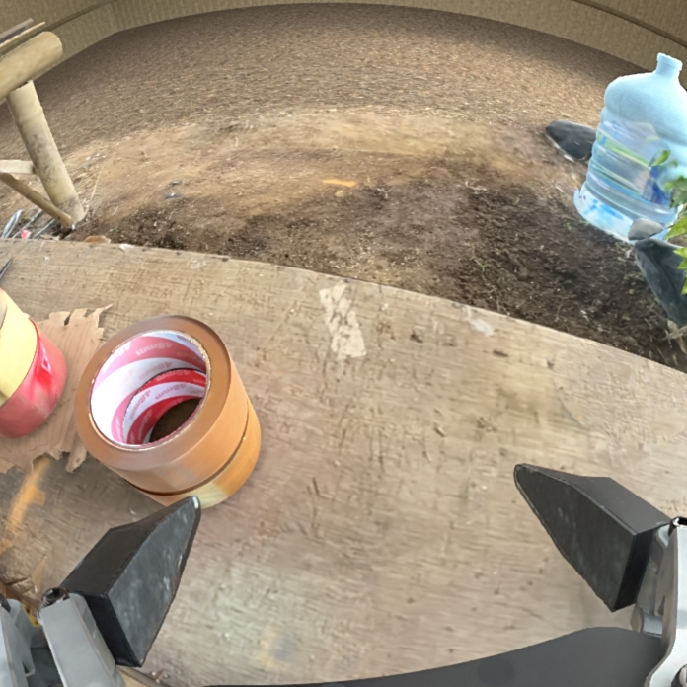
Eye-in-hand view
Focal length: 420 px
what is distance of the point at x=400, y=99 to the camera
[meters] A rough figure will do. About 1.24 meters from the camera.
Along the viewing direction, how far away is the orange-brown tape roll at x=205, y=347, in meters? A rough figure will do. About 0.24 meters.
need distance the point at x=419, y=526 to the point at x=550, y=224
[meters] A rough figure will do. It comes to 0.85 meters.
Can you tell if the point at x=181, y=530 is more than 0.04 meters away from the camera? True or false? true
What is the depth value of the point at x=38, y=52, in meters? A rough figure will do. About 0.61 meters.
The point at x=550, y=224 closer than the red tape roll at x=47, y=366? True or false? false
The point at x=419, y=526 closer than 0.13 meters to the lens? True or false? false
